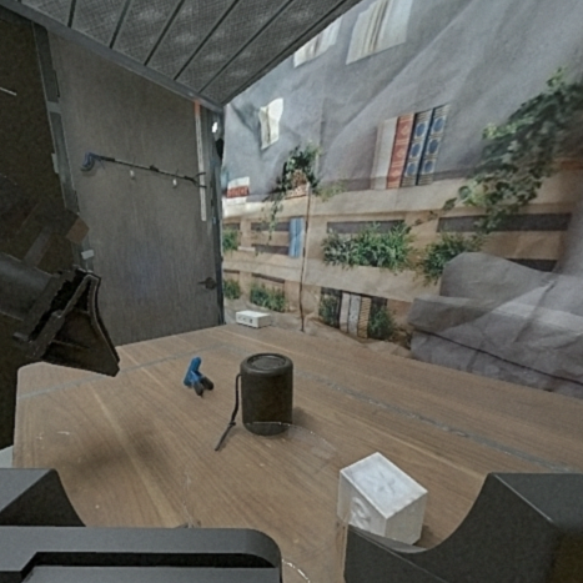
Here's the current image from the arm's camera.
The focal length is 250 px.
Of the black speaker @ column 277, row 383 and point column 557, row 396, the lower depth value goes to the black speaker @ column 277, row 383.
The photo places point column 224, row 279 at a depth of 115.1 cm.
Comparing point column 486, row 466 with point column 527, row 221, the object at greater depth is point column 527, row 221.
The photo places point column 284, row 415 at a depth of 33.3 cm.
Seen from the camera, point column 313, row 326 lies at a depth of 85.4 cm.
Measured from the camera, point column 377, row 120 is 68.2 cm away.
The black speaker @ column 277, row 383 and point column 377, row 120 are 66.8 cm apart.
